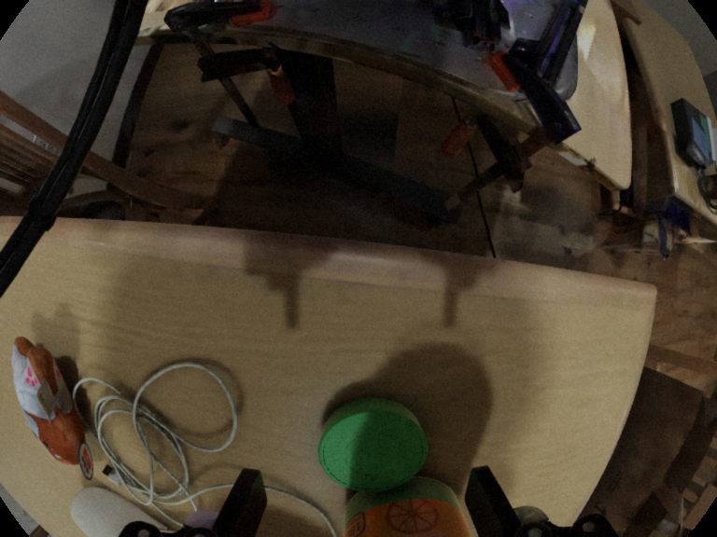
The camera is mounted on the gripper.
Q1. Are your fingers closer to the cylinder at (x=352, y=438) or the white charging cable at (x=133, y=404)? Answer in a sentence.
A1. Of the white charging cable at (x=133, y=404) and the cylinder at (x=352, y=438), the fingertips are closer to the cylinder.

Q2. Are your fingers closer to the point at (x=264, y=358) or the point at (x=66, y=280)? Answer in a sentence.
A2. Of the point at (x=66, y=280) and the point at (x=264, y=358), the fingertips are closer to the point at (x=264, y=358).

Q3. Is the point at (x=212, y=281) less than 200 mm from the gripper's fingertips? Answer yes or no.
A3. Yes

